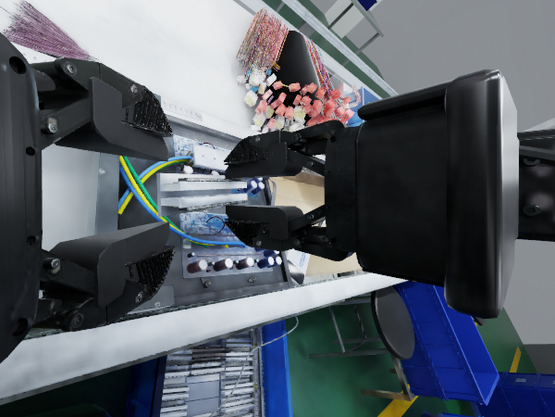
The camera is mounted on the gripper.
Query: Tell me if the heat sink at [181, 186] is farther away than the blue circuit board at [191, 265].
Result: no
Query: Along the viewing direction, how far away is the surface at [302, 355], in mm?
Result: 1409 millimetres
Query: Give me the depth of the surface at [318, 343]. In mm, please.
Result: 1530 millimetres
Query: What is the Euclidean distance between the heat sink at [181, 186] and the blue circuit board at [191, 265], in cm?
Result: 15.4 centimetres
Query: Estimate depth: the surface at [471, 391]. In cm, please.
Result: 133.5 centimetres
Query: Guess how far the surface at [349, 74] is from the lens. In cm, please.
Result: 137.4 centimetres
